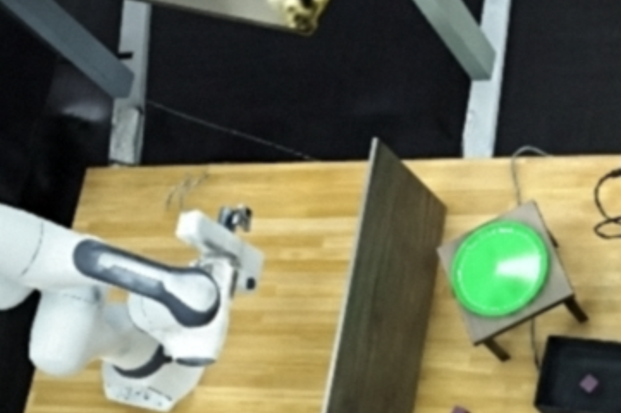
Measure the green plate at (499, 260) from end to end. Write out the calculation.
Actual size ~ 17.3 cm
Opposite edges: (452, 268), (547, 268)
Apparent size = 547 - 452 = 95 px
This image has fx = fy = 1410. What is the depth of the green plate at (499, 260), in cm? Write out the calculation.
Distance from the camera = focal length * actual size / apparent size = 1410 * 17.3 / 95 = 256.8 cm
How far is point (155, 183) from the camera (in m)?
2.976
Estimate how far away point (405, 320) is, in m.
2.556
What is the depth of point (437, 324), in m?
2.634
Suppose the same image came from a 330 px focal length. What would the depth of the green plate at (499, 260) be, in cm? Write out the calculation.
Distance from the camera = focal length * actual size / apparent size = 330 * 17.3 / 95 = 60.1 cm
